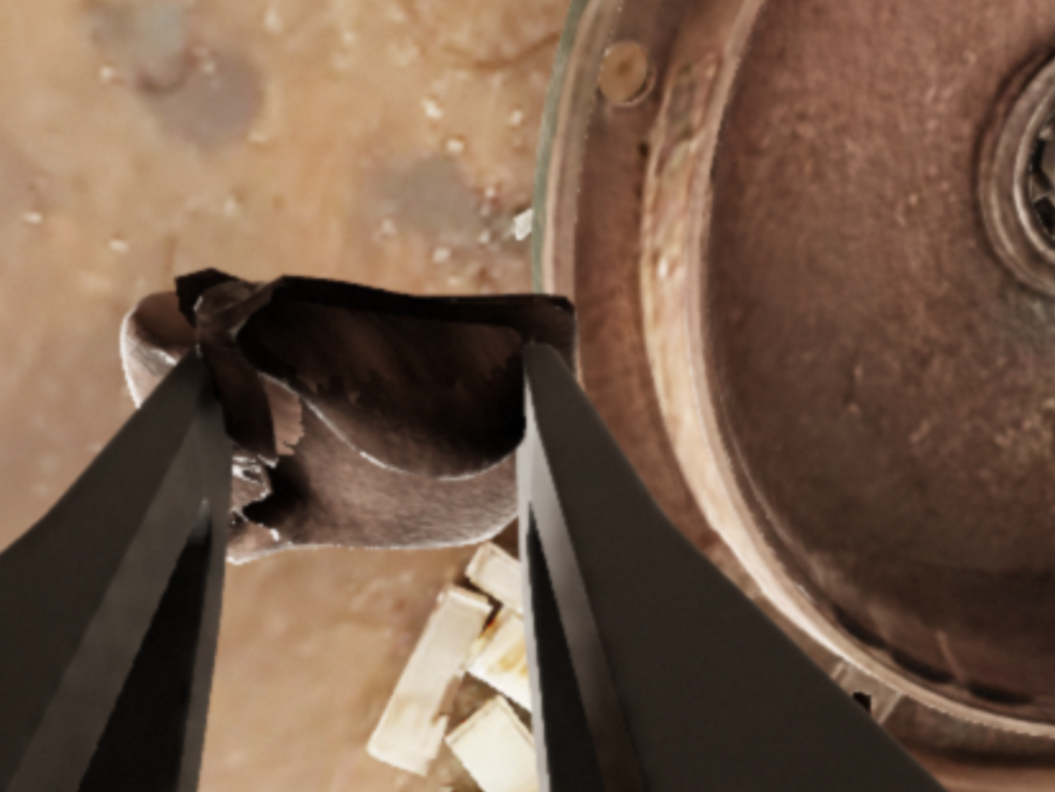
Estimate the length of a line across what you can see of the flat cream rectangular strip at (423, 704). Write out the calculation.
Actual size ≈ 3.4 cm
Opposite edges: (394, 766), (477, 594)
Apparent size = sqrt((477 - 394)^2 + (766 - 594)^2) = 191 px
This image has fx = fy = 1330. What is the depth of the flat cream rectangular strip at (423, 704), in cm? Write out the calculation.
Depth = focal length * actual size / apparent size = 1330 * 3.4 / 191 = 23.7 cm
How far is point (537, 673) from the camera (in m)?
0.117
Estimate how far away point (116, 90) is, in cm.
18.8
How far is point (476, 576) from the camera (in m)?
0.224
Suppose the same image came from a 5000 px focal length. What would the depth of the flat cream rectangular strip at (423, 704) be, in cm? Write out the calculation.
Depth = focal length * actual size / apparent size = 5000 * 3.4 / 191 = 89.0 cm
